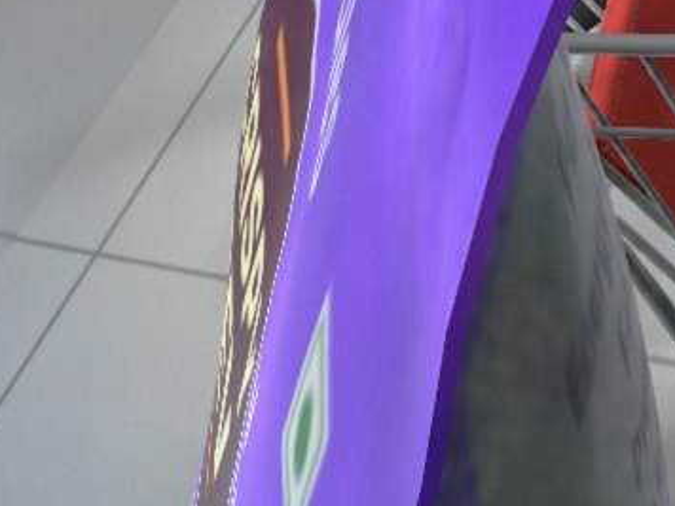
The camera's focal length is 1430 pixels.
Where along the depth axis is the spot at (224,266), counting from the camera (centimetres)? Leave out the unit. 173
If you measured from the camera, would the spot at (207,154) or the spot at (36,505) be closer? spot at (36,505)
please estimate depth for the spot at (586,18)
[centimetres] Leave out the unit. 162
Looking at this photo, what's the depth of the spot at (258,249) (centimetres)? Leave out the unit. 15
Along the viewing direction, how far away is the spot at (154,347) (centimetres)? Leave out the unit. 168
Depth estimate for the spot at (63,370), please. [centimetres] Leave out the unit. 171
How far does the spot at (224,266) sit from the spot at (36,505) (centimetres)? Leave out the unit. 36
